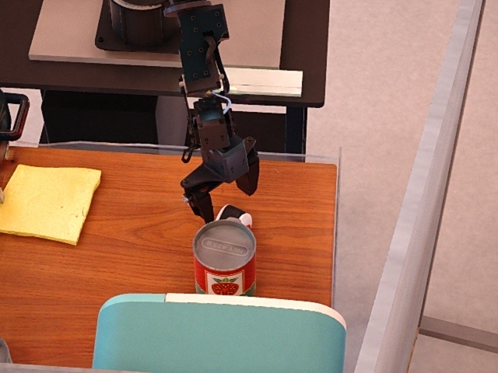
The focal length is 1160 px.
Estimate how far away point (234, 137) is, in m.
1.190
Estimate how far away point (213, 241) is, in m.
1.204
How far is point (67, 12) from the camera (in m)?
1.525
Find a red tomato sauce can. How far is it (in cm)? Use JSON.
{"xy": [229, 273], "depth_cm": 117.7}
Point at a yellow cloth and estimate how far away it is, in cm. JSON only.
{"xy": [51, 212], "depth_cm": 131.1}
